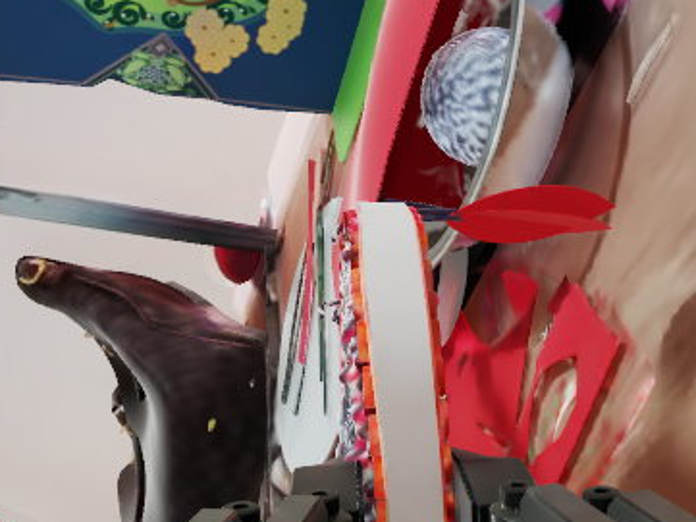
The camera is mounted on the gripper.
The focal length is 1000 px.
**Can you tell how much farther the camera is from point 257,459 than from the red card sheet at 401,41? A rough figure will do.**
Approx. 34 cm.

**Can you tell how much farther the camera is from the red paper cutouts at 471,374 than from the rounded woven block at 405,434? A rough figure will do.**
Approx. 26 cm.

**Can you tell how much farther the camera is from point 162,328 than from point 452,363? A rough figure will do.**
Approx. 34 cm.

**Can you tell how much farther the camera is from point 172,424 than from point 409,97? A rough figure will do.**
Approx. 26 cm.

